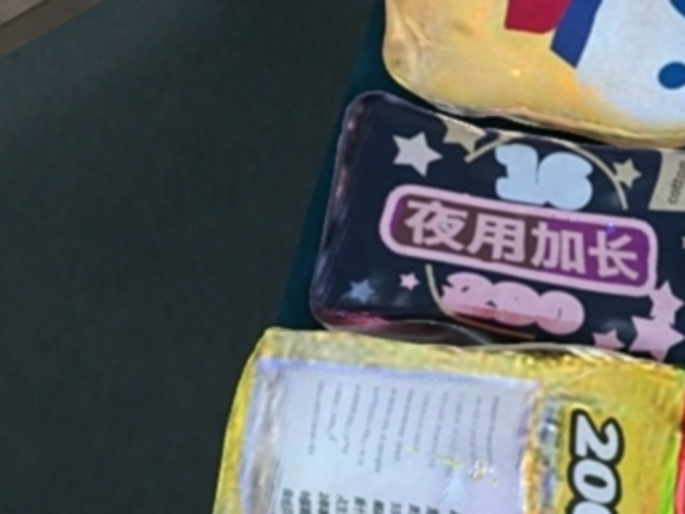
The scene depth at the yellow plush toy at (573,4) is 1.6 metres.
The distance between the lens and point (599,94) is 1.7 metres.
The distance between the lens and point (566,194) is 1.7 metres.
